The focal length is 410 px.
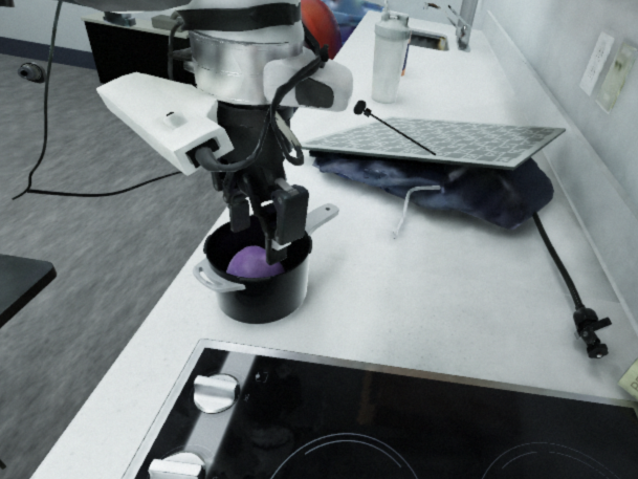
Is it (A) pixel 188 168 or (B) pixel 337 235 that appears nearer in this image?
(A) pixel 188 168

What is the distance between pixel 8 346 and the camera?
1560mm

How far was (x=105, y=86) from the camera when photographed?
362 millimetres

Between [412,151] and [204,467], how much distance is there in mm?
541

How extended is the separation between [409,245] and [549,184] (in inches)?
13.89

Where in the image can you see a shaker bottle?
[387, 71]

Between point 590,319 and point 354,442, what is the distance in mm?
320

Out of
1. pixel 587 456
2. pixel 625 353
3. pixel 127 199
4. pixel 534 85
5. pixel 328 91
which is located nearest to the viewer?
pixel 328 91

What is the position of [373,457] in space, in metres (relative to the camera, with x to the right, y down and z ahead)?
(0.054, 0.197, 0.379)

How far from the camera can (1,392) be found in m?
1.434

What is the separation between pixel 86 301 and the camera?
1.709m

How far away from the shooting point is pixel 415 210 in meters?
0.696

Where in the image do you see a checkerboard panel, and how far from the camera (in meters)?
(477, 145), 0.714 meters

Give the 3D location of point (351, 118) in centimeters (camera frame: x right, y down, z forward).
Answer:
(8.7, -29.3, 98.5)

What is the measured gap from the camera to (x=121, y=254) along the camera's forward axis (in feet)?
6.268

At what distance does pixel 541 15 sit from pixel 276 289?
1.238 m

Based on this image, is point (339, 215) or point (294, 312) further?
point (339, 215)

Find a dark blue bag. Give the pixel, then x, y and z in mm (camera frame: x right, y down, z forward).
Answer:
(471, 193), at (247, -74, 617)

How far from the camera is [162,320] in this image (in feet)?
1.671

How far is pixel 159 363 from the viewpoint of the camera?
466 mm
